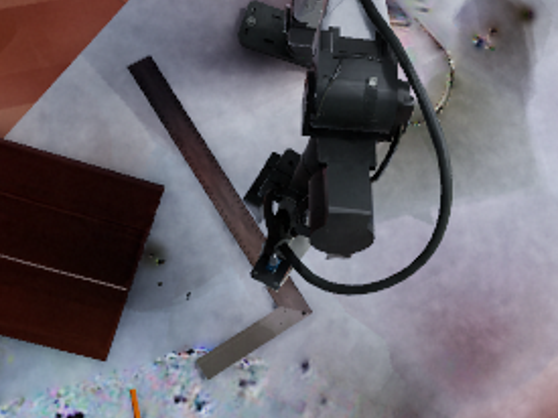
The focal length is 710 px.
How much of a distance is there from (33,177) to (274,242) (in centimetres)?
48.4

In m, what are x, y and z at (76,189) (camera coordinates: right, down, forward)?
(-0.273, -0.026, 1.017)

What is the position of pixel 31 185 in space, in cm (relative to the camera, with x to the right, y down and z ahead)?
(-33.0, -3.1, 101.4)

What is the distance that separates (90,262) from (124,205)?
8.9 cm

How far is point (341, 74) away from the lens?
57.0 centimetres

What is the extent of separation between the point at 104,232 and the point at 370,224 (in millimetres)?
514

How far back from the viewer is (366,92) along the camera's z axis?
56.9cm

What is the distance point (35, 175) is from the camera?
101.7 cm

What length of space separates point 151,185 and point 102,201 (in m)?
0.068

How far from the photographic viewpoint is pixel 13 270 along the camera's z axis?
3.252 ft

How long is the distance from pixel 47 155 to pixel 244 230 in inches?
11.15

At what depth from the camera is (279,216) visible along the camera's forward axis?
0.681m

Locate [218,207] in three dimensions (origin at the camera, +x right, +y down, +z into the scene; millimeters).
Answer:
(-84, -1, 1028)

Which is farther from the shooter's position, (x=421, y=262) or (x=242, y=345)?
(x=242, y=345)

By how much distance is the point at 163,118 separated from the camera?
1.049 metres

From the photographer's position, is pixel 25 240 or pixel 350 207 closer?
pixel 350 207

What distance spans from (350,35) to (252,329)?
52.6cm

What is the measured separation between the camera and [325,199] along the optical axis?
598mm

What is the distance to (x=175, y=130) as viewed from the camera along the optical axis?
1047mm

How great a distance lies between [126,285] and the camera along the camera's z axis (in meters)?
0.996

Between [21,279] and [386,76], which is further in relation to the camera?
[21,279]
